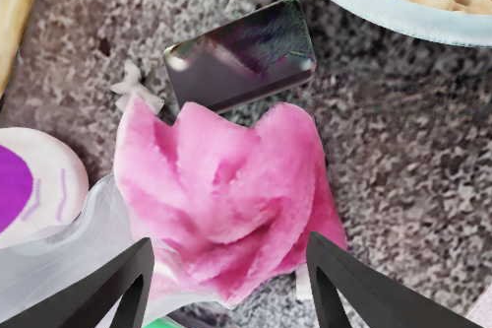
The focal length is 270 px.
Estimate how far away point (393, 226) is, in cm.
22.7
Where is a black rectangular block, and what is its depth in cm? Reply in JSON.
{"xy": [257, 51], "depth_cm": 19.3}
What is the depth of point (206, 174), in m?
0.19
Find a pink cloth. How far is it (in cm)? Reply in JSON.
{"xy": [254, 208], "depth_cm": 20.1}
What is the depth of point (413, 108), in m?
0.21
